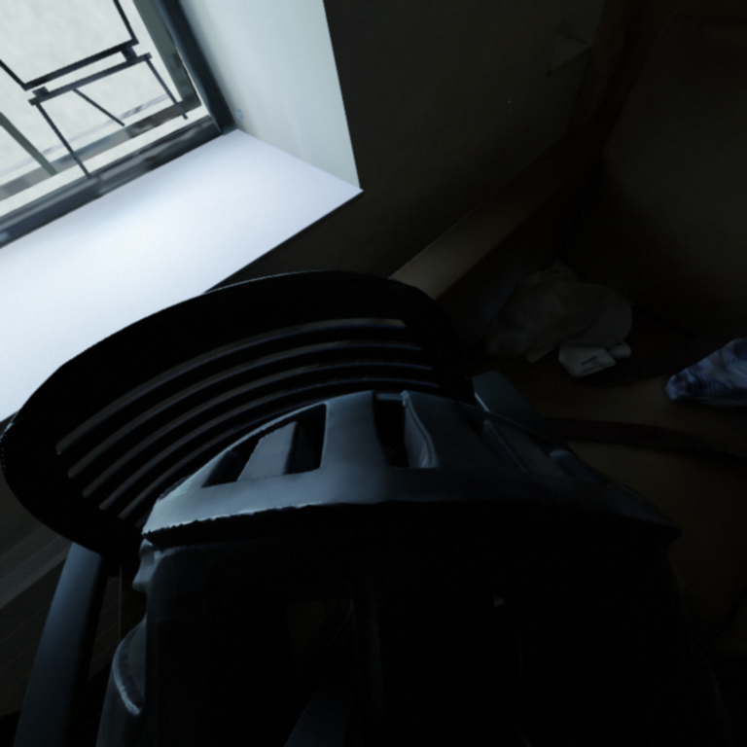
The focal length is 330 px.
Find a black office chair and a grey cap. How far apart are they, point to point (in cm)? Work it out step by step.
Black office chair: at (151, 335), depth: about 30.5 cm
Grey cap: at (575, 320), depth: about 62.3 cm
Offset across the image: about 59.8 cm
Depth offset = 62.3 - 30.5 = 31.8 cm
Straight-line distance = sqrt(offset across the image^2 + depth offset^2) = sqrt(59.8^2 + 31.8^2) = 67.7 cm
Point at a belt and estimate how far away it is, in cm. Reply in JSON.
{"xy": [623, 431], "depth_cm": 56.6}
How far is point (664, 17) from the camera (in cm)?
65.5
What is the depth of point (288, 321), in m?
0.33
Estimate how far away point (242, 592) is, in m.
0.07
